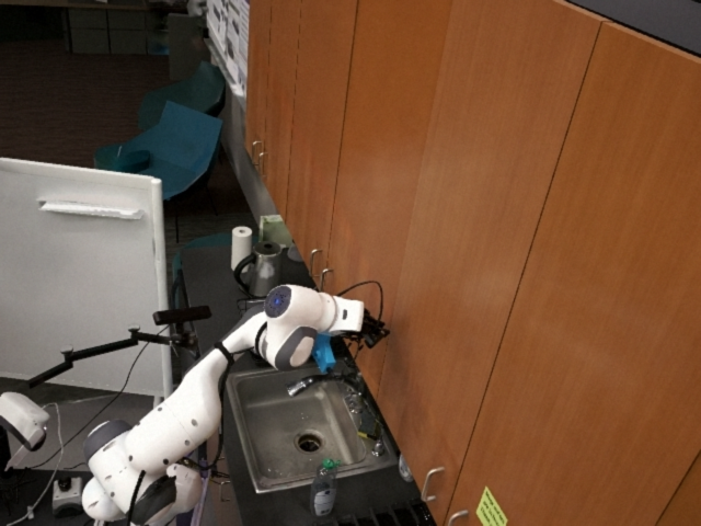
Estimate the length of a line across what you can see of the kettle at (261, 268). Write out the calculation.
Physical span ≈ 19.8 cm
Edges: (236, 265), (282, 271)
Span in pixels = √((282 - 236)² + (271 - 265)²) = 46 px
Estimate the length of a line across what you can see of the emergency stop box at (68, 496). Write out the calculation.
Physical span ≈ 11.0 cm
Edges: (68, 476), (68, 516)
Span in pixels = 516 - 476 = 40 px
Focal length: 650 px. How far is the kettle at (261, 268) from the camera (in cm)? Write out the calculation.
Distance = focal length · physical span / span in pixels = 650 · 19.8 / 46 = 279.8 cm
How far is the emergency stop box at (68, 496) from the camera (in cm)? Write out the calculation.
Distance = focal length · physical span / span in pixels = 650 · 11.0 / 40 = 178.8 cm
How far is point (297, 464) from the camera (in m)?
2.29
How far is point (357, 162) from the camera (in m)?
1.66
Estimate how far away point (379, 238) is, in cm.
157.2
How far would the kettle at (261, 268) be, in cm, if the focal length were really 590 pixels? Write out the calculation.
Distance = focal length · physical span / span in pixels = 590 · 19.8 / 46 = 254.0 cm
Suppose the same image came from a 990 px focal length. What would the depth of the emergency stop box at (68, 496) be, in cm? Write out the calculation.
Distance = focal length · physical span / span in pixels = 990 · 11.0 / 40 = 272.2 cm
